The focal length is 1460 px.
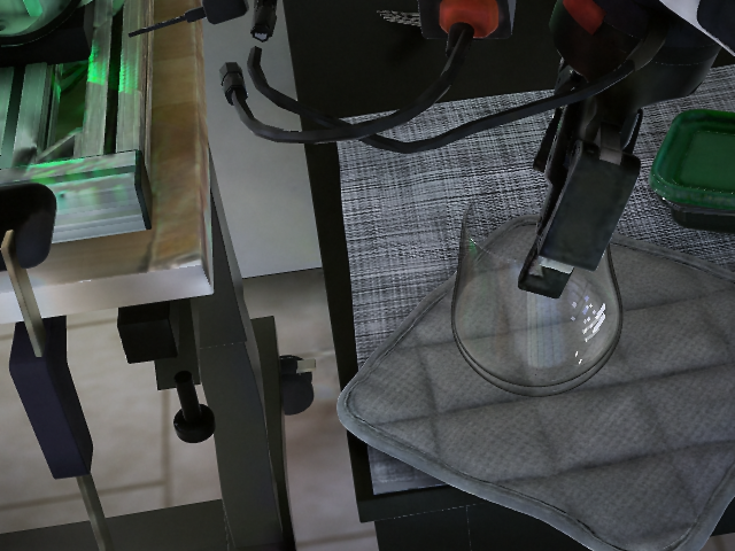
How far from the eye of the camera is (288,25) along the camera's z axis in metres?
1.11

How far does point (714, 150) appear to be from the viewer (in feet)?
2.91

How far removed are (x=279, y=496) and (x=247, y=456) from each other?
0.15 metres

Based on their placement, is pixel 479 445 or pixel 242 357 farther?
pixel 242 357

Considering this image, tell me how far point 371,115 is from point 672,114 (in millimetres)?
203

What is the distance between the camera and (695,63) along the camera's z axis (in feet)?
2.02

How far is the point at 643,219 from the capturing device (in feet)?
2.94

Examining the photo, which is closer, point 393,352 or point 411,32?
point 393,352

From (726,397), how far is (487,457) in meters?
0.13

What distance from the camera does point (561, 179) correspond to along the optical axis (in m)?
0.66

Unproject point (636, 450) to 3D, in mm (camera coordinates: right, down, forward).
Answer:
(138, 90, 747)

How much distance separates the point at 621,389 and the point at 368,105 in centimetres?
32.9

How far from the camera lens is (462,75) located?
1035 mm

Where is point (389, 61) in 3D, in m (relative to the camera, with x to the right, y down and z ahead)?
(0.016, -0.155, 1.057)

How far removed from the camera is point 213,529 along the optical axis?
156.0 cm

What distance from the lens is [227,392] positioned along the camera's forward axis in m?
1.39

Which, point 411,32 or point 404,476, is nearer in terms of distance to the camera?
point 404,476

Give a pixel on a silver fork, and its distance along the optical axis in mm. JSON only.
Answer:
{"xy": [415, 22], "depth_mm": 1079}
